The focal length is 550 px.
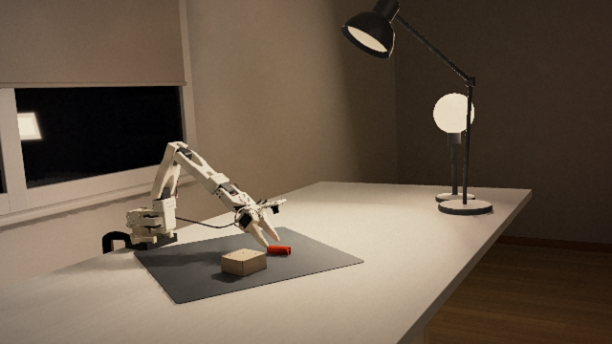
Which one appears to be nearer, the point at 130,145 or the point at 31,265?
the point at 31,265

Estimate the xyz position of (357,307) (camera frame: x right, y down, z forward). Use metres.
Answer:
(0.084, 0.222, 0.896)

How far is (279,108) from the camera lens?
9.184ft

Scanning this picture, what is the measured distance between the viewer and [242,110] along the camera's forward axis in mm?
2526

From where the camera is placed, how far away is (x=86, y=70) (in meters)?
1.751

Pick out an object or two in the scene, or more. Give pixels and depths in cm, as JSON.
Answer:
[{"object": "beige cardboard box", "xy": [253, 261], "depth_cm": 108.5}]

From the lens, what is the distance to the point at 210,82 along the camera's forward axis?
2.328 metres

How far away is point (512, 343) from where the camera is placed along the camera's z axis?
2430 millimetres

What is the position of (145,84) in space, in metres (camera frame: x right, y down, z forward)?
(-0.574, -0.313, 1.958)

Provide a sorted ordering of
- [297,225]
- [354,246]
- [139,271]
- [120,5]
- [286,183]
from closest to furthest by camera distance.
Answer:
[139,271], [354,246], [297,225], [120,5], [286,183]

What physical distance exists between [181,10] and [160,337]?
1596 mm

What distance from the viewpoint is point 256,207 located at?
1.231m

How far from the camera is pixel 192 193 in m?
2.246

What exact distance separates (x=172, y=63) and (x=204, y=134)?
1.125 ft

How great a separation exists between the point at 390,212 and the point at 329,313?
0.746 metres

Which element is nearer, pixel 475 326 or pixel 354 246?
pixel 354 246

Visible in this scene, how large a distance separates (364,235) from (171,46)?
117.0 centimetres

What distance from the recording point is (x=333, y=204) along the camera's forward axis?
68.95 inches
